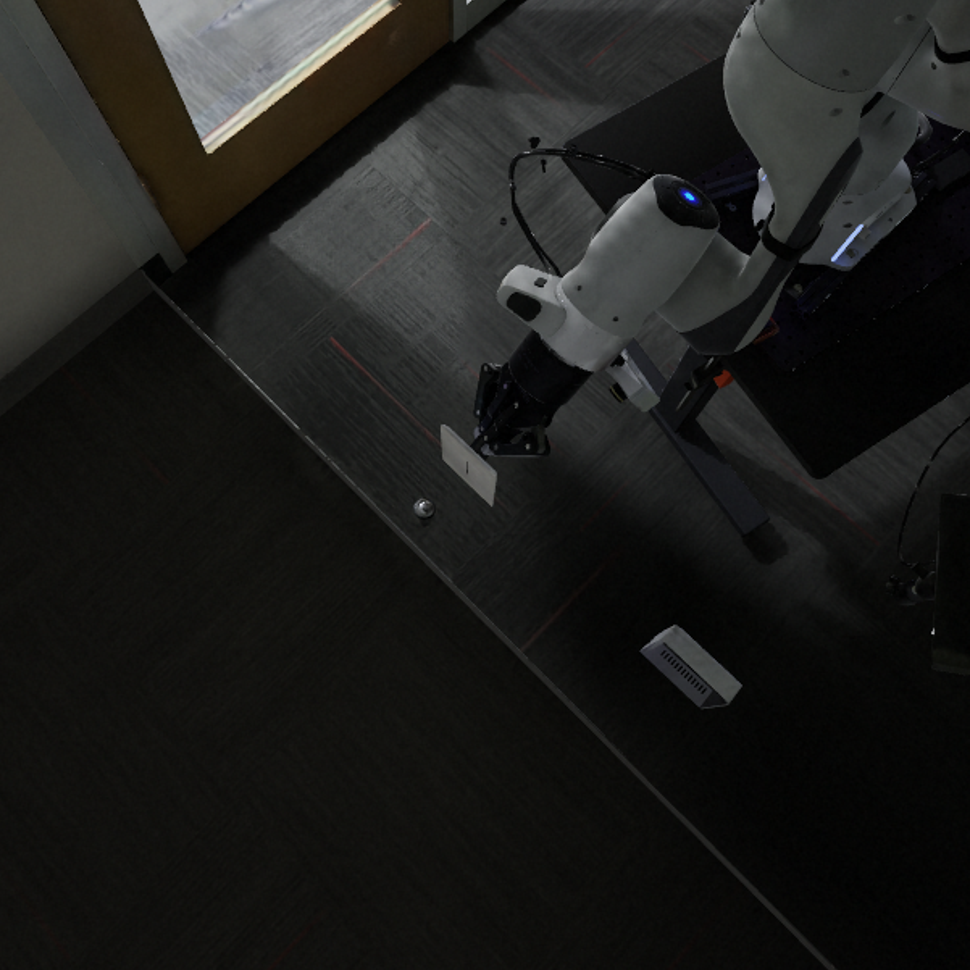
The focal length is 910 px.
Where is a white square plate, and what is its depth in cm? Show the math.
Location: (467, 459)
Edge pixels: (440, 438), (495, 490)
Apparent span = √((495 - 440)² + (490 - 438)²) = 76 px
Real span ≈ 8.0 cm
Depth = focal length · real span / apparent span = 910 · 8.0 / 76 = 95.8 cm
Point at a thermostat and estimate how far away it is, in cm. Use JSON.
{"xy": [719, 686], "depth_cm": 83.5}
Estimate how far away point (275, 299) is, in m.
2.219
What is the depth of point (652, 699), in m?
1.898
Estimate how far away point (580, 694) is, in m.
1.904
